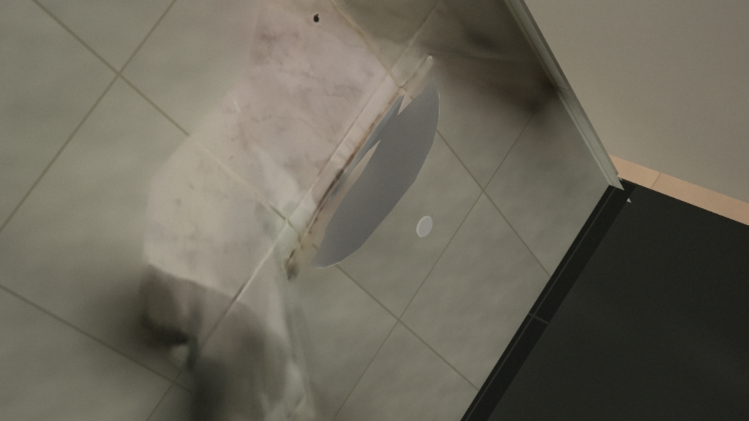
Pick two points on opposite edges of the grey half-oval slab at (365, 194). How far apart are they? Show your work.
Actual span ~ 38.5 cm
Endpoints: (314, 267), (438, 93)
Apparent span = sqrt((438 - 314)**2 + (267 - 93)**2) = 214 px
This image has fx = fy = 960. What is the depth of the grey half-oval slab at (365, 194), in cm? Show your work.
Distance = focal length * actual span / apparent span = 960 * 38.5 / 214 = 172.7 cm
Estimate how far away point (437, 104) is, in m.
1.733
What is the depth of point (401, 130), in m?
1.688
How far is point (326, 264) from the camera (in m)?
1.668
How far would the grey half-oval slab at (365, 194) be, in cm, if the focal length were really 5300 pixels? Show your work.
Distance = focal length * actual span / apparent span = 5300 * 38.5 / 214 = 953.5 cm
